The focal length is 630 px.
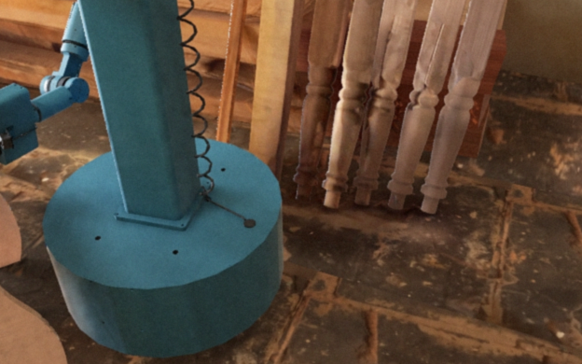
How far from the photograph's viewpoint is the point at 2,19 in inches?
92.06

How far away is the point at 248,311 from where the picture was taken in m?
1.447

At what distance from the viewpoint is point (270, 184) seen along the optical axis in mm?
1547

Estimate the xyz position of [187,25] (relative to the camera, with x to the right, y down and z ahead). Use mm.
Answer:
(-331, -501, 2015)

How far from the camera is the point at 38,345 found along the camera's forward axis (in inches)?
51.72

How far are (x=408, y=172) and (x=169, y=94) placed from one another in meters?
0.845

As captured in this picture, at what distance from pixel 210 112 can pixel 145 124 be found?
94.0 cm

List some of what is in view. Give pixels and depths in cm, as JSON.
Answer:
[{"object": "turned wooden post", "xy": [361, 72], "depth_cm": 178.9}, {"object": "yellow wooden beam", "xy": [282, 10], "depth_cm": 179.4}]

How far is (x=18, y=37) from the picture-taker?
241.3cm

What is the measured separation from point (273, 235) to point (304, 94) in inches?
29.18

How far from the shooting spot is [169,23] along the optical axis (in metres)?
1.215

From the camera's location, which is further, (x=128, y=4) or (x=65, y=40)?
(x=65, y=40)

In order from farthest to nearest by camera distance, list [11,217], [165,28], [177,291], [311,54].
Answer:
[311,54] → [11,217] → [177,291] → [165,28]

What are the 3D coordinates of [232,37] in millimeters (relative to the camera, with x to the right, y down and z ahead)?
(-180, -445, 1937)

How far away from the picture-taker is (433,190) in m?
1.841

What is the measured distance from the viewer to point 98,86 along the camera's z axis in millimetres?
1249

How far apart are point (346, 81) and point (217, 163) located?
0.465 meters
